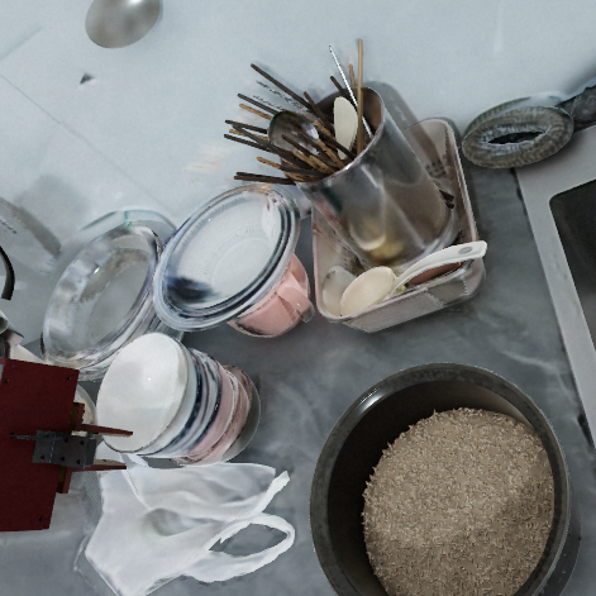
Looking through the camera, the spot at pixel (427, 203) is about 0.724 m away.
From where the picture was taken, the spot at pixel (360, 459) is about 0.610 m away.
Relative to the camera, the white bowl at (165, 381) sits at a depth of 0.755 m.
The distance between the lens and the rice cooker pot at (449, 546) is 0.556 m.
